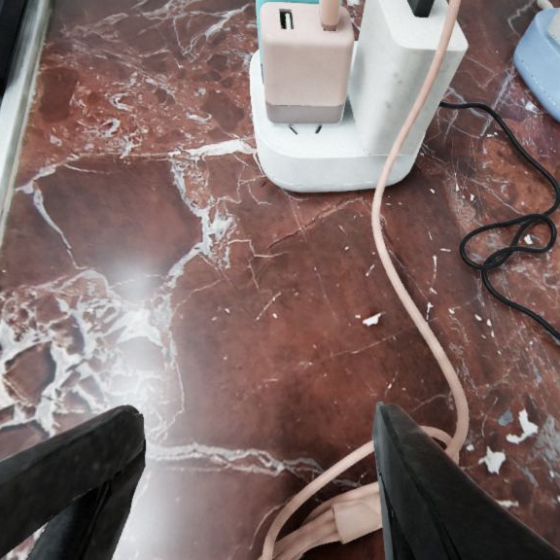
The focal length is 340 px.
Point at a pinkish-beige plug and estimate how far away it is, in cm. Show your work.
Location: (314, 87)
Edge pixels: (262, 64), (351, 61)
Apparent size = sqrt((351 - 262)^2 + (64 - 61)^2) = 89 px
True size: about 4.0 cm
Distance from the camera = focal length * true size / apparent size = 340 * 4.0 / 89 = 15.3 cm
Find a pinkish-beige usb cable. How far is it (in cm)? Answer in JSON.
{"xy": [352, 506], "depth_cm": 13.4}
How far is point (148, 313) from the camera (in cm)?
16.5
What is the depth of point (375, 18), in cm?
14.4
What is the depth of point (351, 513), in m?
0.13
